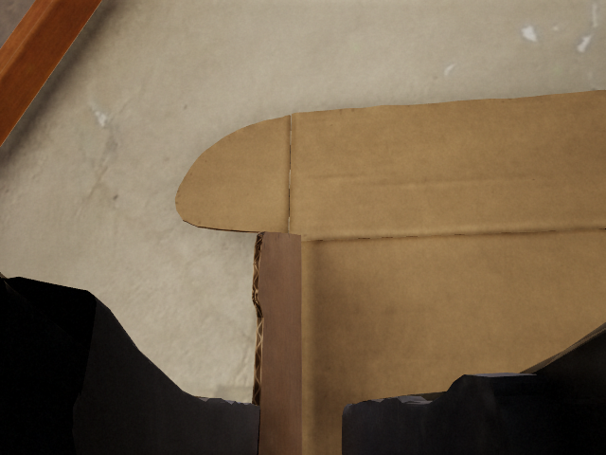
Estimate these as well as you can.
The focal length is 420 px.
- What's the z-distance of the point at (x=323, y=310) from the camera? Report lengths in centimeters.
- 12.4 centimeters
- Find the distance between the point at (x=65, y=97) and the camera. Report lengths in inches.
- 7.7 inches
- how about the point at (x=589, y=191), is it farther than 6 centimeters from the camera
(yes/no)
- yes
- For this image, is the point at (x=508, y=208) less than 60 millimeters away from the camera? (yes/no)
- no
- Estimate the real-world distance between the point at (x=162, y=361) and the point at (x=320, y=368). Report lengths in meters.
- 0.076 meters
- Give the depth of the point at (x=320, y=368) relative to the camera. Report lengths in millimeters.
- 118 millimeters
